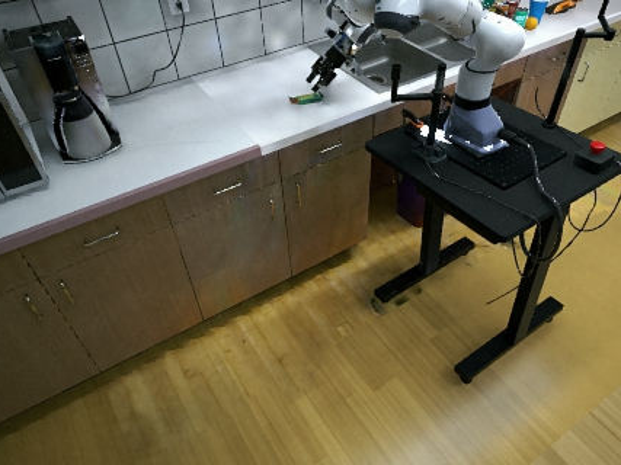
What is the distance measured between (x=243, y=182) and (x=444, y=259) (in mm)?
1087

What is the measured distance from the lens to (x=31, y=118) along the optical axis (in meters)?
1.818

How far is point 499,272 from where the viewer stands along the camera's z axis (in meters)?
2.326

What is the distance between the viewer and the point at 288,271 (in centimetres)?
219.1

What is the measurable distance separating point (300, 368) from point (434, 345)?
1.899 ft

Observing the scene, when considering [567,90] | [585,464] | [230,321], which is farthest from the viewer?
[567,90]

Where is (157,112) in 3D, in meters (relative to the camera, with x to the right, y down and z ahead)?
(-0.572, -0.450, 1.844)

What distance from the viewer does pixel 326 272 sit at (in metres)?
2.378

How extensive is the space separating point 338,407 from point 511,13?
77.90 inches

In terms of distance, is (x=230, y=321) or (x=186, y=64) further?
(x=230, y=321)

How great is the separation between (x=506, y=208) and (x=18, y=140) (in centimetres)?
140.2

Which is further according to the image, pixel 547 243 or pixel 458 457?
pixel 458 457

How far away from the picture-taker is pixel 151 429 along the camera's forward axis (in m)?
1.857

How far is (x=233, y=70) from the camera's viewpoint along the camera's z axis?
207.4cm

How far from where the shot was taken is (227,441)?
1809mm

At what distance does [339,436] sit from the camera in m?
1.797

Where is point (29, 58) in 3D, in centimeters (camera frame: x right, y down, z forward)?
(-81.2, -50.3, 143.7)
